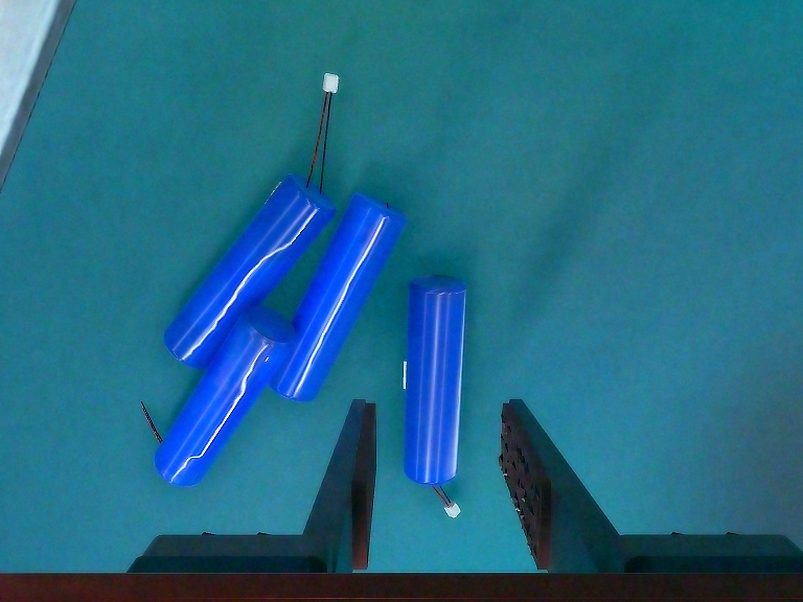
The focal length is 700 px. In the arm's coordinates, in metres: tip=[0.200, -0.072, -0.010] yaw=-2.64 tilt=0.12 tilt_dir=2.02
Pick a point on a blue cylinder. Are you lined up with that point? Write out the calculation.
Blue cylinder: pixel (423, 435)
Spot straight below the gripper: (433, 399)
Offset right in the picture ≈ -0.003 m
Offset up in the picture ≈ -0.013 m
Picture right, in the arm's axes = (cos(yaw), sin(yaw)) = (cos(-2.64), sin(-2.64)) = (-0.877, -0.481)
Picture up, in the arm's axes = (-sin(yaw), cos(yaw)) = (0.481, -0.877)
Move = offset right × picture right + offset up × picture up = -0.003 × (-0.877, -0.481) + (-0.013) × (0.481, -0.877) = (-0.004, 0.013) m
Goal = tip + move = (0.200, -0.072) + (-0.004, 0.013) = (0.196, -0.059) m
Distance to move = √((-0.004)² + 0.013²) = 0.014 m
Lined up (within 0.02 m)? 0.014 < 0.02, so yes
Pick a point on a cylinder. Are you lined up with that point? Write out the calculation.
Cylinder: pixel (258, 251)
Spot straight below the gripper: (433, 399)
Offset right in the picture ≈ -0.052 m
Offset up in the picture ≈ 0.047 m
Picture right, in the arm's axes = (cos(yaw), sin(yaw)) = (cos(-2.64), sin(-2.64)) = (-0.877, -0.481)
Picture up, in the arm's axes = (-sin(yaw), cos(yaw)) = (0.481, -0.877)
Move = offset right × picture right + offset up × picture up = -0.052 × (-0.877, -0.481) + 0.047 × (0.481, -0.877) = (0.068, -0.016) m
Goal = tip + move = (0.200, -0.072) + (0.068, -0.016) = (0.268, -0.088) m
Distance to move = √(0.068² + (-0.016)²) = 0.070 m
Lined up (within 0.02 m)? 0.070 ≥ 0.02, so no
